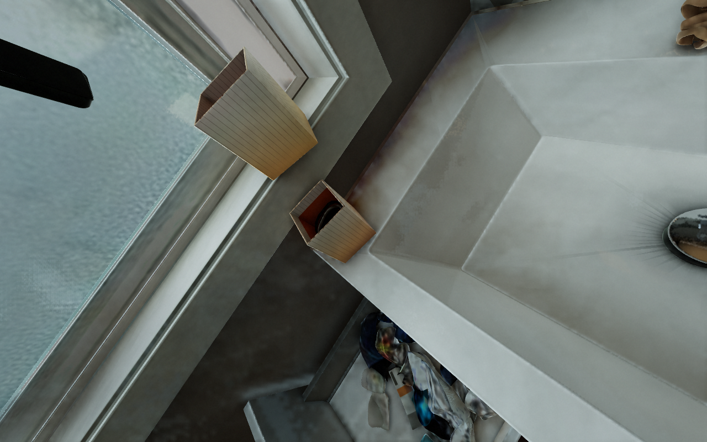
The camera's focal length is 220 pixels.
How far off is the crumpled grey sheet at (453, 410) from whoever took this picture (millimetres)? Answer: 335 mm, roughly.
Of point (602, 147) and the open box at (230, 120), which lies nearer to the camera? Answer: Going with the open box at (230, 120).
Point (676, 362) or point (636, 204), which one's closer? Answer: Point (676, 362), I think.
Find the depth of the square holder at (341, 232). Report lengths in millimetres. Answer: It's about 274 mm away.
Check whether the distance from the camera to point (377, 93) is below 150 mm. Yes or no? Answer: no
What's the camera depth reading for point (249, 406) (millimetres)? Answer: Estimated at 393 mm.
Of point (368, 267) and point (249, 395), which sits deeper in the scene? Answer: Point (249, 395).
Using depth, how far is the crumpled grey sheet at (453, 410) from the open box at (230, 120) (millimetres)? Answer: 477 mm
